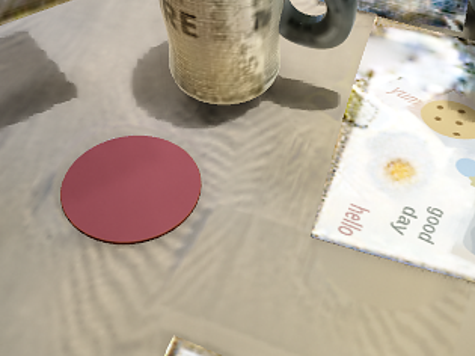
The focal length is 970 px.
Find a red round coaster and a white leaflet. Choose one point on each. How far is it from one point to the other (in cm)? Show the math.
Red round coaster: pixel (103, 198), depth ≈ 61.6 cm
White leaflet: pixel (429, 138), depth ≈ 67.7 cm
Offset across the image ≈ 21.5 cm
Depth offset = 67.7 - 61.6 = 6.1 cm
Total distance = √(offset across the image² + depth offset²) = √(21.5² + 6.1²) = 22.3 cm
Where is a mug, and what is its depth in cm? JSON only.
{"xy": [216, 50], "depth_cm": 64.5}
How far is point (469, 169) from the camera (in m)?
0.656
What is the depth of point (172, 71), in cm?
69.2
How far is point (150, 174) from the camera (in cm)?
63.3
